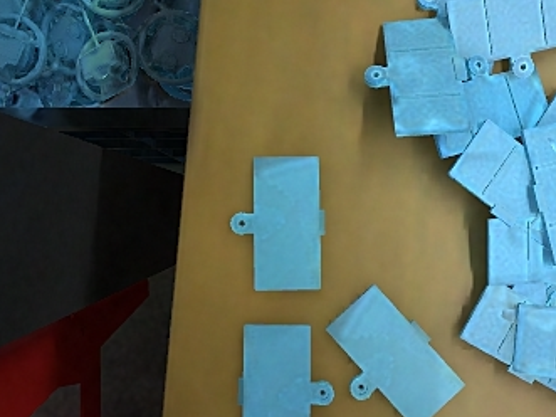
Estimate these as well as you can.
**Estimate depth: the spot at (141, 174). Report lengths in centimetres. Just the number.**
48.2

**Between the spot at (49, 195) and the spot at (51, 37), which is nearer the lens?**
spot at (49, 195)

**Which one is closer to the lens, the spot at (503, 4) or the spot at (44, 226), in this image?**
spot at (503, 4)

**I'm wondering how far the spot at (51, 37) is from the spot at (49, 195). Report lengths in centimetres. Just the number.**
50.6

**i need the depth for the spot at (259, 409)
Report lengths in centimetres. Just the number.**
16.8

